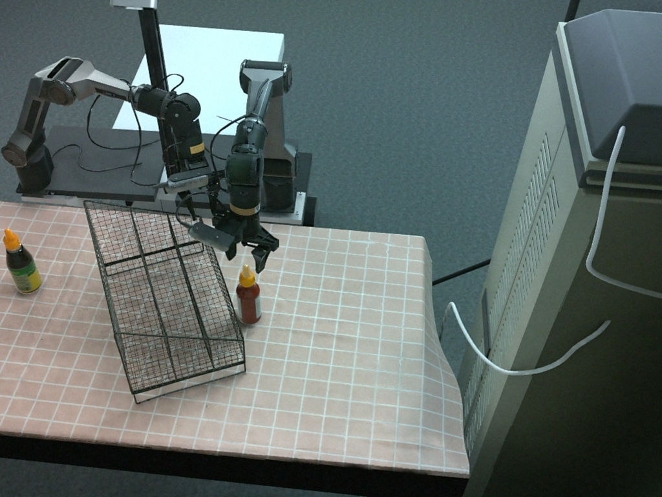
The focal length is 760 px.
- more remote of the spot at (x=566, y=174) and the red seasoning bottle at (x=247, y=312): red seasoning bottle at (x=247, y=312)
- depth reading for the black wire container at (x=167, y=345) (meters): 1.39
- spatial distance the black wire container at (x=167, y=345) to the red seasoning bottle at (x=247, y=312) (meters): 0.24
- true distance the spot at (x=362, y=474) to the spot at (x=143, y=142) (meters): 1.04
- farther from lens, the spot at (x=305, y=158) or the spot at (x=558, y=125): spot at (x=305, y=158)
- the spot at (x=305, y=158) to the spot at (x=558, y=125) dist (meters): 1.68
